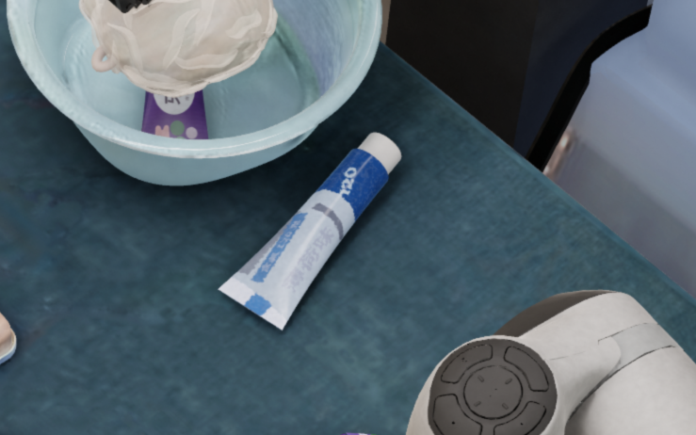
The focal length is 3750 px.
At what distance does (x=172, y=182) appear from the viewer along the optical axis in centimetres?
258.9

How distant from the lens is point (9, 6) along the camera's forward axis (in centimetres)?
256.9

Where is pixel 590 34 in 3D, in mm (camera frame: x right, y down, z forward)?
(184, -139, 2852)

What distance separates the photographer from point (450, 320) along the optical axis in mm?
2561

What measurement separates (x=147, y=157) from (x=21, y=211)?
0.337ft

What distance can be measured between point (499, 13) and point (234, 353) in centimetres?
39.9

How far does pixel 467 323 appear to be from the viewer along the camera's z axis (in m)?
2.561

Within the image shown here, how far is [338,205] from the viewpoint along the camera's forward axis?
2.573 meters

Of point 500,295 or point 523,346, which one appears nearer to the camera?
point 523,346

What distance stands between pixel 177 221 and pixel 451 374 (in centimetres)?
59.5

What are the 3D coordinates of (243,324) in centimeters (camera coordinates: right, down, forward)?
(-7.1, 7.3, 254.8)

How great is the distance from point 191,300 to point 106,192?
4.19 inches

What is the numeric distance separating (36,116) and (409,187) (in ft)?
0.876

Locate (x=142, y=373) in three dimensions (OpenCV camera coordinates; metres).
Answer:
(-0.138, 0.105, 2.521)

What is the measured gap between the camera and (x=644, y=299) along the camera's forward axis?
101.62 inches

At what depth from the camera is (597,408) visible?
206.6cm

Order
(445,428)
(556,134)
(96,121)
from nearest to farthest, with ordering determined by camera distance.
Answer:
(445,428) → (96,121) → (556,134)

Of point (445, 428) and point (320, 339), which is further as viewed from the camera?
point (320, 339)

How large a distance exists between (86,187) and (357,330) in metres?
0.218

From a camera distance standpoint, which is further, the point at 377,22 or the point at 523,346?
the point at 377,22

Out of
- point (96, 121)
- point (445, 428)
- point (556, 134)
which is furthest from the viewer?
point (556, 134)

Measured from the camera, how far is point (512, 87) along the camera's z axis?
283.6 centimetres

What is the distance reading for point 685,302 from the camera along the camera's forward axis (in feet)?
8.471
